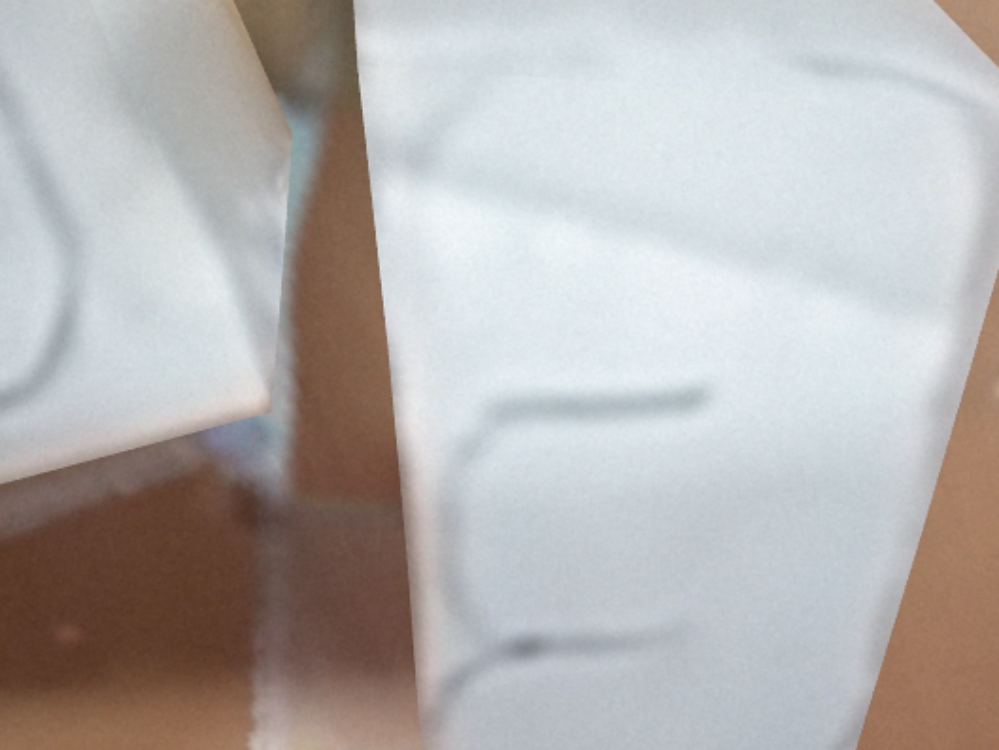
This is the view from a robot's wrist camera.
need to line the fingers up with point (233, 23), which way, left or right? left
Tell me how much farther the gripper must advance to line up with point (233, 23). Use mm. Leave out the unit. 38
